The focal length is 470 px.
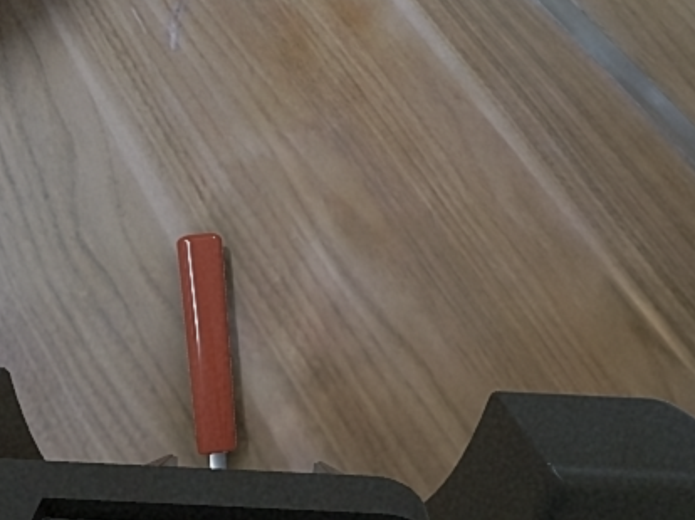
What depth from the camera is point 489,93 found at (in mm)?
261

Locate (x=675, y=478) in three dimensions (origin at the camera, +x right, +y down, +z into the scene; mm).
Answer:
(26, 17, 48)

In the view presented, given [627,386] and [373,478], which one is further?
[627,386]

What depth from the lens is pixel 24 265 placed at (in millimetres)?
183

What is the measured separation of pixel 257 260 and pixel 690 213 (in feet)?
0.724

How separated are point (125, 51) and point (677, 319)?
11.74 inches

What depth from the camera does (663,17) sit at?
302 mm

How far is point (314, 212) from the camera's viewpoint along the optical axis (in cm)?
22.2

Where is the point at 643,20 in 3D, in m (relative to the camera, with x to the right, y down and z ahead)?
(0.168, -0.145, 0.297)

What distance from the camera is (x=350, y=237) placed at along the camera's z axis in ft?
0.737

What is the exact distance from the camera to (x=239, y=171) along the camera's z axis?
0.709 feet

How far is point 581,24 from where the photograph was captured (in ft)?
0.938

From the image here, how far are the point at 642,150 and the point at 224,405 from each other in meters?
0.249

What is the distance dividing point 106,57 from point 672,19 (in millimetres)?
329

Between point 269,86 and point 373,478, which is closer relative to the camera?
point 373,478

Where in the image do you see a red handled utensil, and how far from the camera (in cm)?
(214, 331), 18.7 cm

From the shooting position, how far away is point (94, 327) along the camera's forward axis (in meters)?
0.187
